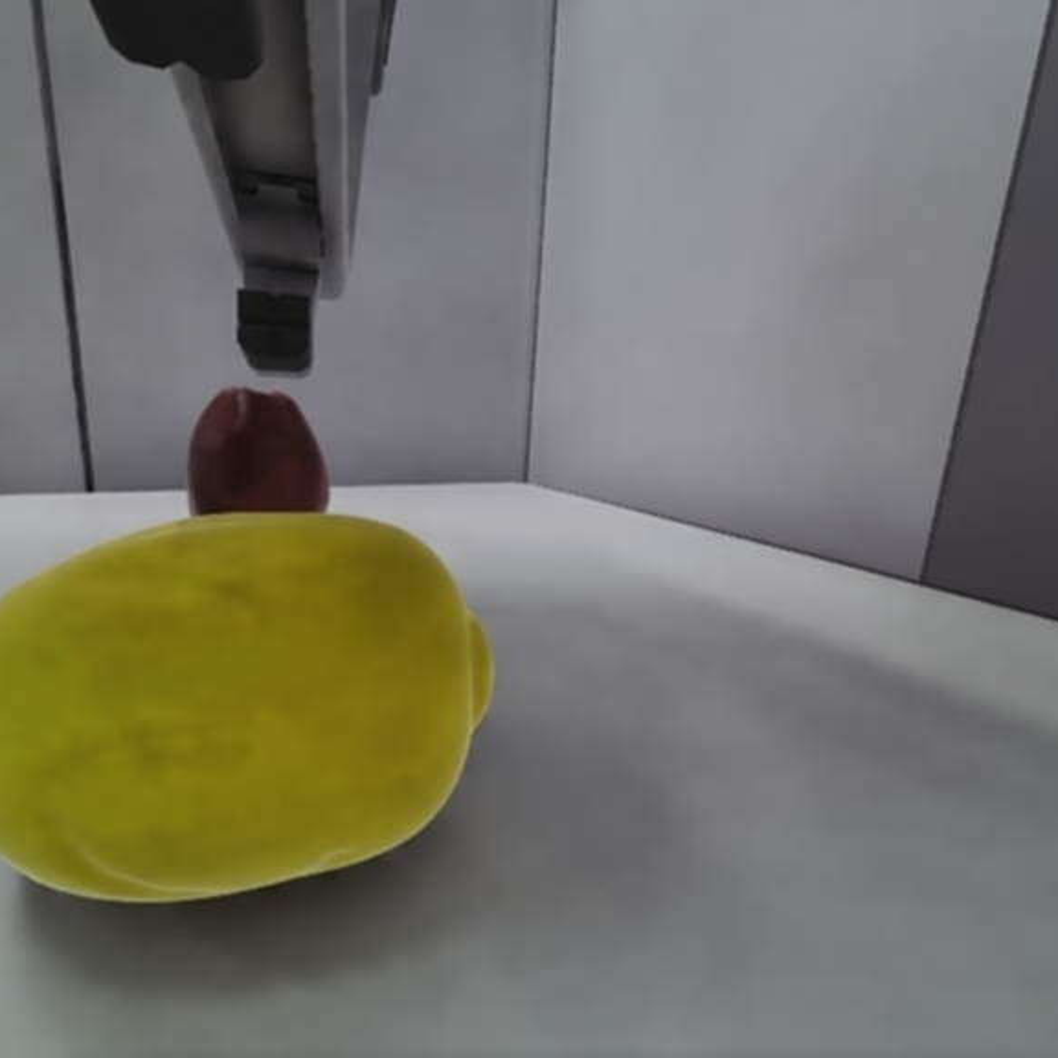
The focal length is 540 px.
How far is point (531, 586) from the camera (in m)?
0.247
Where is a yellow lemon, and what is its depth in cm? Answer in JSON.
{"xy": [46, 735], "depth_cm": 6.1}
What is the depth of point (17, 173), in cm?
36.9
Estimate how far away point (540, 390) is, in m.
0.582
